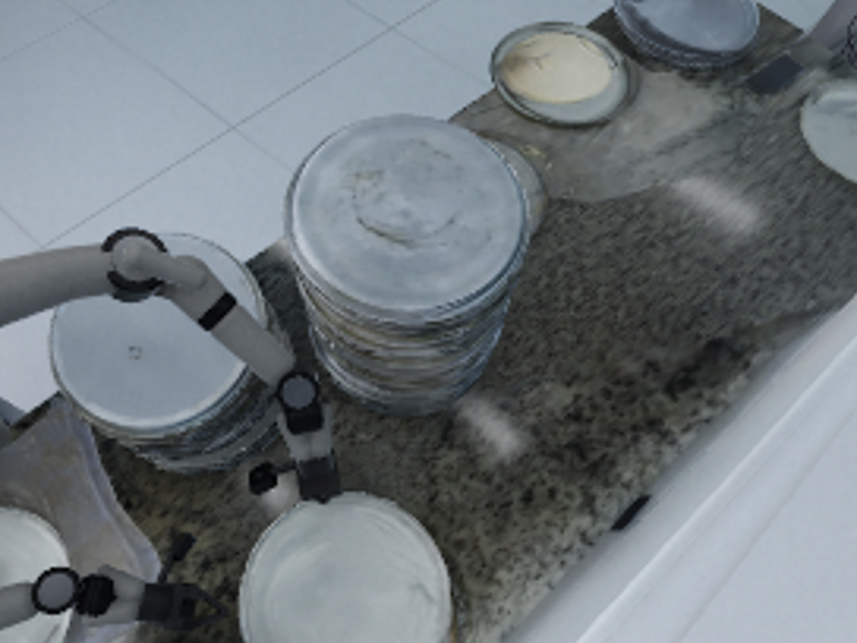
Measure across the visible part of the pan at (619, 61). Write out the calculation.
True size ~ 34.5 cm
Edges: (491, 74), (629, 74)
Size in pixels = 629 - 491 = 138 px
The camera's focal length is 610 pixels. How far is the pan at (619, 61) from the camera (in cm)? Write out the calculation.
Depth = focal length * true size / size in pixels = 610 * 34.5 / 138 = 152.5 cm
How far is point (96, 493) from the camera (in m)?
1.133
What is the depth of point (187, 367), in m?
0.985
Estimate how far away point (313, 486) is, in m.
0.971
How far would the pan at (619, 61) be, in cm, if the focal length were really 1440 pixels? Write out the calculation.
Depth = focal length * true size / size in pixels = 1440 * 34.5 / 138 = 360.0 cm
